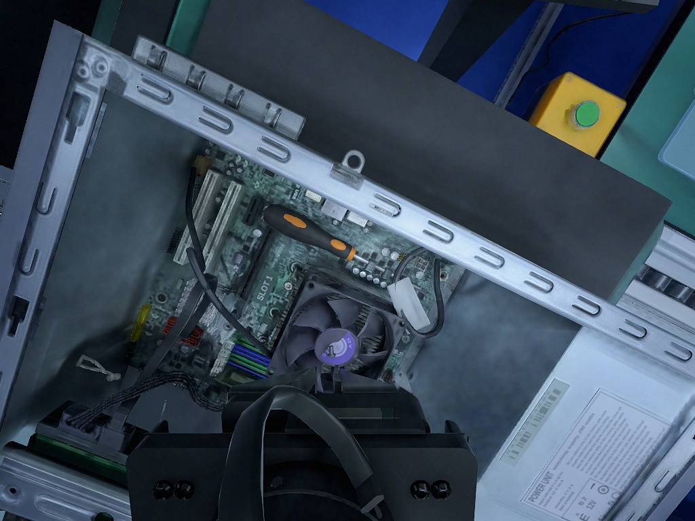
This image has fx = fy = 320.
farther from camera: the spot at pixel 113,448 than the spot at pixel 58,79? Answer yes or no.
=> yes
The spot at pixel 657,443 or the spot at pixel 294,78, which one's closer?
=> The nearer to the camera, of the spot at pixel 294,78 and the spot at pixel 657,443, is the spot at pixel 657,443.
The spot at pixel 317,119 or the spot at pixel 546,446: which one is nearer the camera?
=> The nearer to the camera, of the spot at pixel 317,119 and the spot at pixel 546,446, is the spot at pixel 546,446.
Give me the range from the camera to the spot at pixel 55,488. Report lengths in mm.
=> The camera depth at the spot at pixel 55,488 is 182 millimetres.
How far is the spot at pixel 294,78 from the spot at pixel 317,119, in mm?
=> The distance separating the spot at pixel 294,78 and the spot at pixel 317,119 is roughly 38 millimetres.
Please compute the straight-line distance between the spot at pixel 58,79 and the spot at pixel 113,448. Report lengths in mm.
=> In the real scene, the spot at pixel 58,79 and the spot at pixel 113,448 are separated by 193 millimetres, point to point.
I'd like to know the distance between the spot at pixel 55,488 and the spot at pixel 657,443. Report lengths in mm.
=> The distance from the spot at pixel 55,488 to the spot at pixel 657,443 is 330 millimetres.
